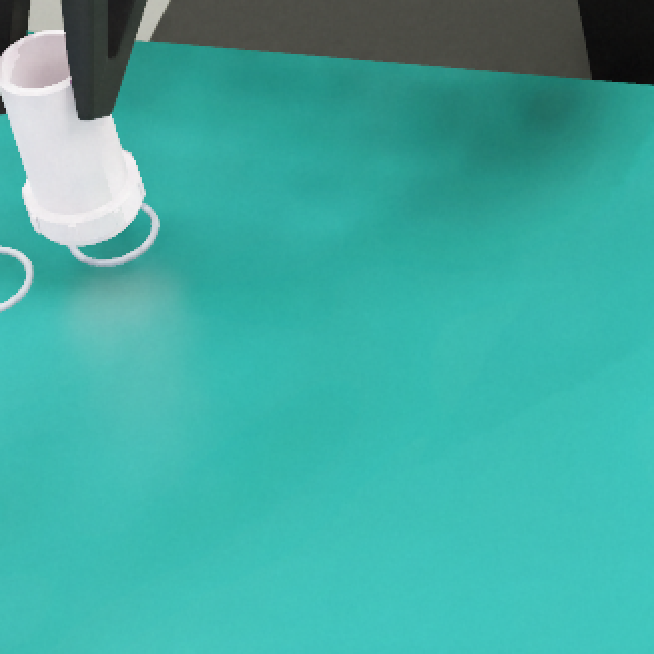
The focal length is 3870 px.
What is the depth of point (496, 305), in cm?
95.4
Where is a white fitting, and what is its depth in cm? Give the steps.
Location: (99, 189)
Opposite edges: (31, 34), (100, 241)
Size in pixels = √((100 - 31)² + (241 - 34)²) = 218 px
True size ≈ 5.5 cm
Distance = focal length · true size / size in pixels = 3870 · 5.5 / 218 = 97.6 cm
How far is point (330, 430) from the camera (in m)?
0.934
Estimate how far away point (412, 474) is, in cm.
92.0
